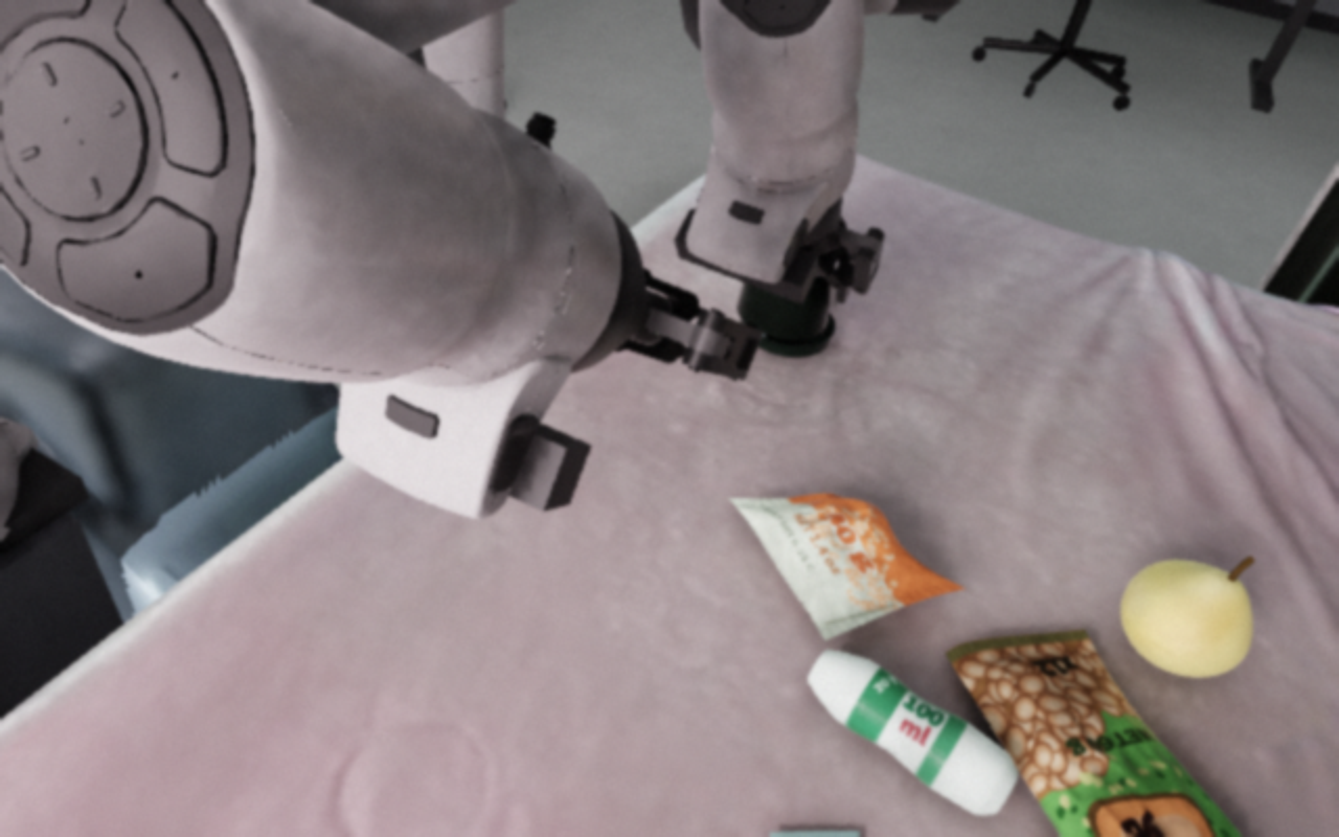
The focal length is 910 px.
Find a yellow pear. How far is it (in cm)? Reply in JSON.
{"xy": [1212, 637], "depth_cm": 53.2}
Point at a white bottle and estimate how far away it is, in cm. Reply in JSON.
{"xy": [886, 718], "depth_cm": 48.6}
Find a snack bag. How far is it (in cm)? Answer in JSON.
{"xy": [1105, 737], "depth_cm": 49.9}
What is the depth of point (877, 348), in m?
0.799
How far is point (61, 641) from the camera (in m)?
0.583
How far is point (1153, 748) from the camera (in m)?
0.500
